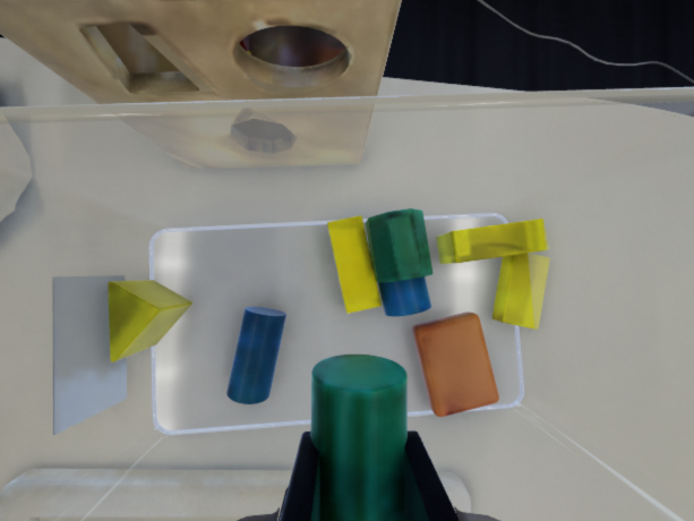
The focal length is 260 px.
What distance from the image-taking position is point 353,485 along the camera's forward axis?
0.066 metres

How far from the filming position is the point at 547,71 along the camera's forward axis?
1041mm

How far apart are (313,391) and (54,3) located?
14.3 cm

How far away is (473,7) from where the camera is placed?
3.404ft

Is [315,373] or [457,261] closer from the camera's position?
[315,373]

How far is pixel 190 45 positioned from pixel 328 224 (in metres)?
0.111

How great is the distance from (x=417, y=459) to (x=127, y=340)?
0.174 meters

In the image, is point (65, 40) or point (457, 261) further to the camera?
point (457, 261)

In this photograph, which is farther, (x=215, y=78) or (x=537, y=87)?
(x=537, y=87)

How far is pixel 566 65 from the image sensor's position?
3.434 feet

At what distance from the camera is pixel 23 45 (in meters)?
0.091

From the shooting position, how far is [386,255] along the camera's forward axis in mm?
170

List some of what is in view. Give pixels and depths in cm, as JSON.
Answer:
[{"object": "orange-brown slab", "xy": [468, 361], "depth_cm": 18.9}, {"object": "blue cylinder", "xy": [258, 349], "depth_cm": 17.1}, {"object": "yellow block", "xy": [502, 242], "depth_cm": 18.2}, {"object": "yellow bar", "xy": [365, 293], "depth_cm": 17.8}, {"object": "dark green block", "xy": [410, 249], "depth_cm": 16.6}, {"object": "green cylinder", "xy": [376, 435], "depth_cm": 6.7}]

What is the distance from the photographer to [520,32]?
104.3 centimetres

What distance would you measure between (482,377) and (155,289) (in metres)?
0.243

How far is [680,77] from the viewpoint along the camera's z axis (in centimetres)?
107.2

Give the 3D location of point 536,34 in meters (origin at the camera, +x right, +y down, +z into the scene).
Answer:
(0.751, -0.894, 1.039)

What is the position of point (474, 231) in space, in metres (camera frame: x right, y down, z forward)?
(0.089, -0.020, 0.181)
